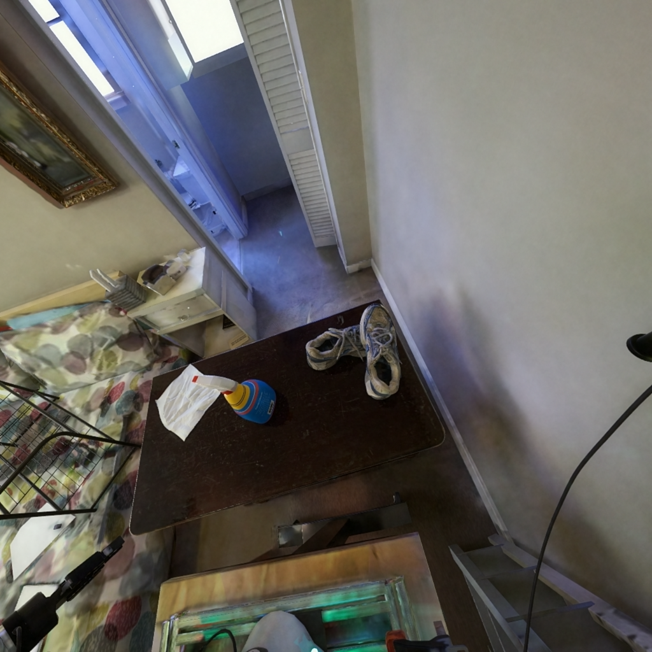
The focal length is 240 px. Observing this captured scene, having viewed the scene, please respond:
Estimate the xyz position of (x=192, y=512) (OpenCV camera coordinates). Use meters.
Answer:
(-0.366, 0.511, 0.656)

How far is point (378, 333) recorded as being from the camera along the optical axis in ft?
2.19

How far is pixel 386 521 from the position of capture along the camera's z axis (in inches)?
41.29

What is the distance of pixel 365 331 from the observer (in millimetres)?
689

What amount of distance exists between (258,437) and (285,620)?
367 millimetres

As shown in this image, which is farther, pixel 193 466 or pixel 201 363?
pixel 201 363

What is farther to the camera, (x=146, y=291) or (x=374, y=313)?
(x=146, y=291)

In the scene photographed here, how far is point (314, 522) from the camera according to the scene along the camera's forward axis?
3.618 feet

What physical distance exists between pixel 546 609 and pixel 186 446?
115.2cm

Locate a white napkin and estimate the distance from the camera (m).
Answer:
(174, 413), 0.819 m

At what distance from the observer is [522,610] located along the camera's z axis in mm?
688

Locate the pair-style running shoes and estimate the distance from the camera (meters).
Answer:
(377, 382), 0.610 meters

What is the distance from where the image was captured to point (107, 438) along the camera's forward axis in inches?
44.39

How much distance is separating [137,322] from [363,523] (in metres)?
1.65

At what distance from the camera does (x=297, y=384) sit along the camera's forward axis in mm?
770

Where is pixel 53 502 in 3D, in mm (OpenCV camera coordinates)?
(-1157, 749, 1013)

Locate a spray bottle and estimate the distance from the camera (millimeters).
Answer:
[251,402], 636 millimeters

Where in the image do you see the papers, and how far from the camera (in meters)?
[28,548], 1.079 meters

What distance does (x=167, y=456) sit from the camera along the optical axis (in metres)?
0.75

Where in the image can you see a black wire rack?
[111, 440]

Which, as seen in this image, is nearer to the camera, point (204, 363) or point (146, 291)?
point (204, 363)

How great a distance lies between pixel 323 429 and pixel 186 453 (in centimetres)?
44.1
